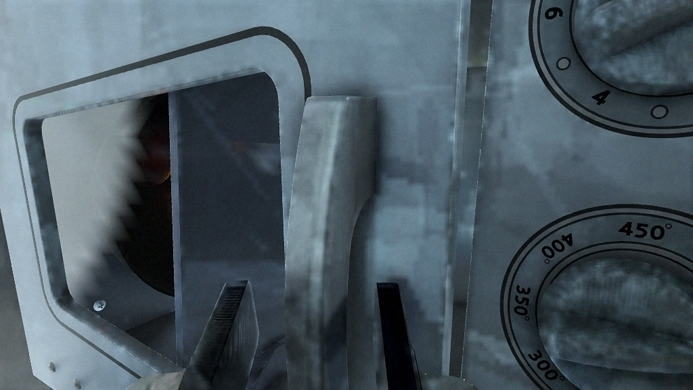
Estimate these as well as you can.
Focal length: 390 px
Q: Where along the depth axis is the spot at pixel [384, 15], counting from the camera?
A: 10.1 cm
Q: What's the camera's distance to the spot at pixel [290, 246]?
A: 9.6 cm
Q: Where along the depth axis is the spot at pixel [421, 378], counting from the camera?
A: 7.8 cm
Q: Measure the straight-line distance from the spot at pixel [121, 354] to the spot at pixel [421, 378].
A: 19.2 cm
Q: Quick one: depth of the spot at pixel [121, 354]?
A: 20.7 cm
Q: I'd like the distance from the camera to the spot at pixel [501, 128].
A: 10.6 cm
